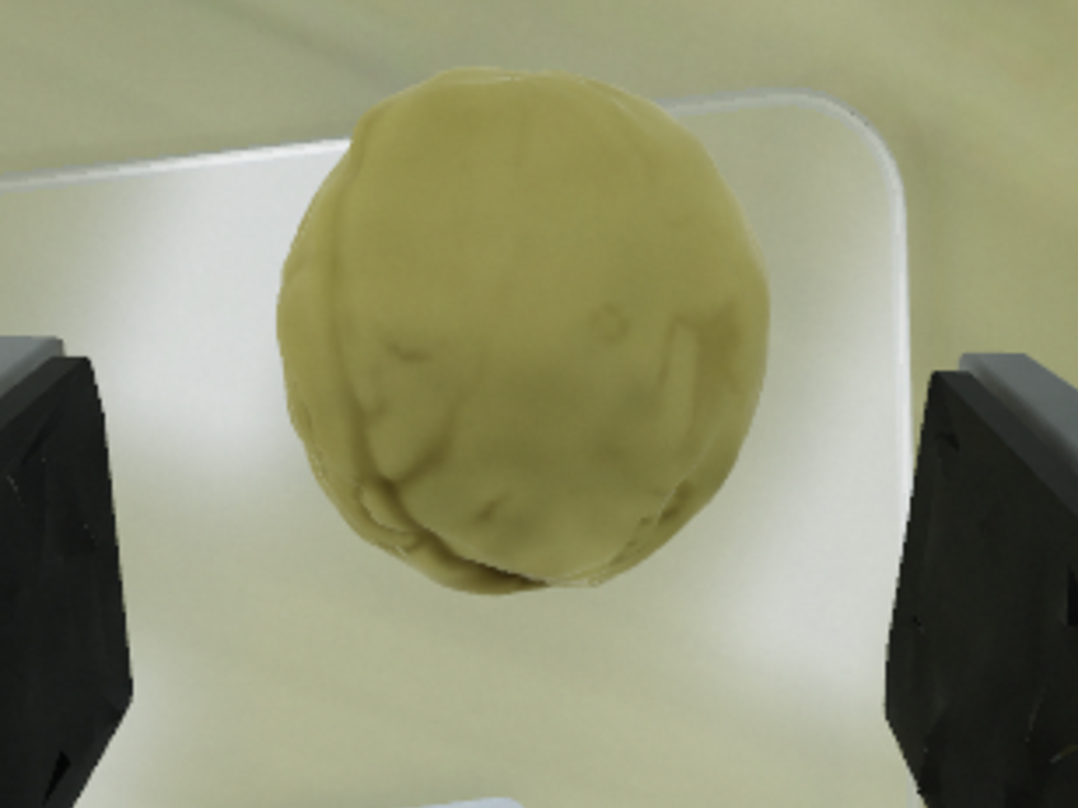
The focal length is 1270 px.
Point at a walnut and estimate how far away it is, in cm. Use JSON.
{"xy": [509, 320], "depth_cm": 8.1}
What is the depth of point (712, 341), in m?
0.088
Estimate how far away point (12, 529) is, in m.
0.063
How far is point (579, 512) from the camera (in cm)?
8.7
